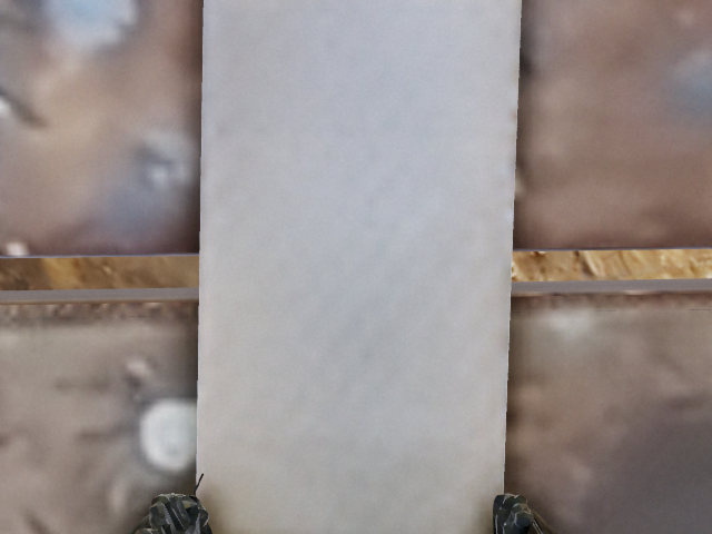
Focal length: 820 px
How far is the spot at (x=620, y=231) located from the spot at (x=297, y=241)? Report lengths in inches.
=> Approximately 1.5 inches.
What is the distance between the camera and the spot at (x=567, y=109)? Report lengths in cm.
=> Approximately 9.7 centimeters.
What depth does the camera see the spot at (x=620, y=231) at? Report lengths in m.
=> Approximately 0.098 meters.
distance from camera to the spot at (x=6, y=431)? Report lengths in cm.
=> Approximately 10.2 centimeters.
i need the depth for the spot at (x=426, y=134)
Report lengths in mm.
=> Approximately 94 millimeters.
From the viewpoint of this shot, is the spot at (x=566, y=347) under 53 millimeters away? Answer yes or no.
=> No.
